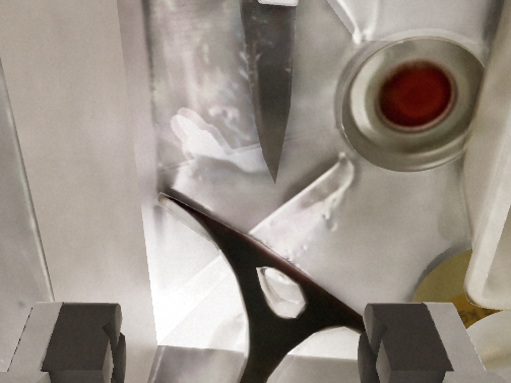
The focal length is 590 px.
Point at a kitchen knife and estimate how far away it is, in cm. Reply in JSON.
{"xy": [267, 49], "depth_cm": 40.9}
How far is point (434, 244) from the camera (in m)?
0.503
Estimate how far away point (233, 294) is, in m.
0.548
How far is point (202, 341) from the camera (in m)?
0.575
